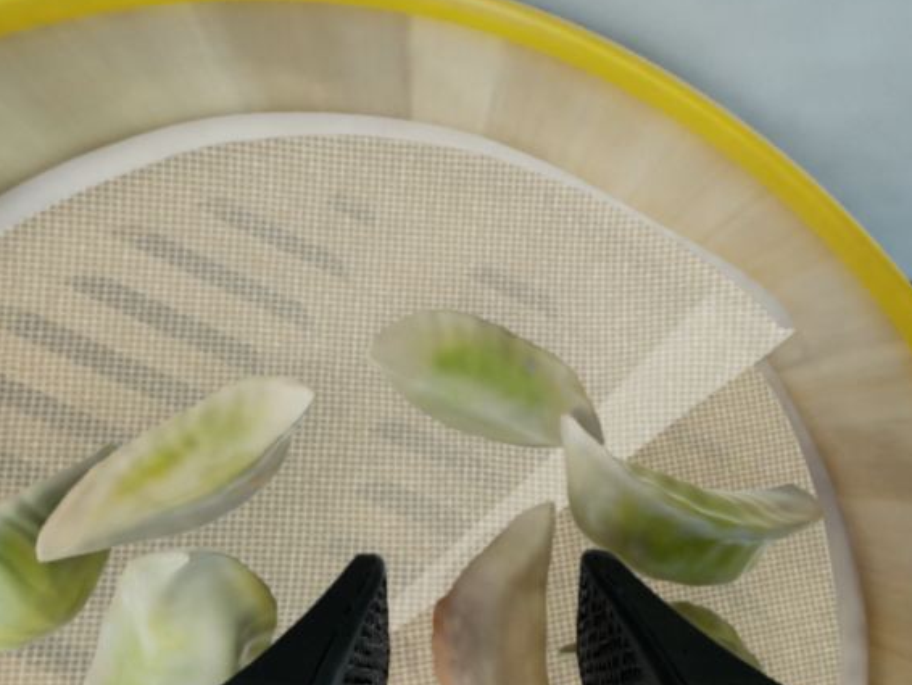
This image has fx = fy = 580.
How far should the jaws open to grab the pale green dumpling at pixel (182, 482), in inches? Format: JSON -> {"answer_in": 0.9}
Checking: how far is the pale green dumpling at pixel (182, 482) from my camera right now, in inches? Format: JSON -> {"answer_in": 4.0}
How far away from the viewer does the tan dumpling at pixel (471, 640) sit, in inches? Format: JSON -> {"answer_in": 4.3}
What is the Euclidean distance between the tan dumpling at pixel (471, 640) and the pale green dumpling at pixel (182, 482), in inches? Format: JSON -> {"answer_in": 2.4}
